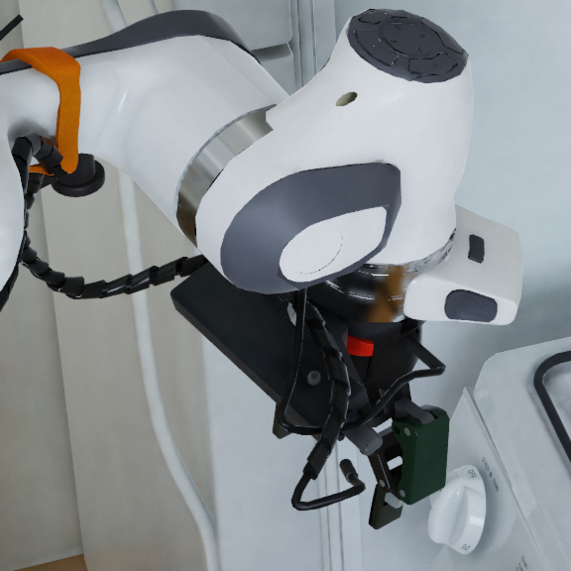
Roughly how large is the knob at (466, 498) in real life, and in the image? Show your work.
Actual span ≈ 5.7 cm
Edge pixels: (446, 545), (478, 471)
Span in the image = √((478 − 446)² + (545 − 471)²) = 81 px
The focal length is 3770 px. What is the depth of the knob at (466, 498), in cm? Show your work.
Depth = focal length × actual span ÷ span in the image = 3770 × 5.7 ÷ 81 = 265.3 cm
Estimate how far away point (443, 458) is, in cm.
222.3
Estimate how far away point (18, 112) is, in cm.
201.1
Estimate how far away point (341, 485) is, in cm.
278.9
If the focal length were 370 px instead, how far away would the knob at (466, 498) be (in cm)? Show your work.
Depth = focal length × actual span ÷ span in the image = 370 × 5.7 ÷ 81 = 26.0 cm
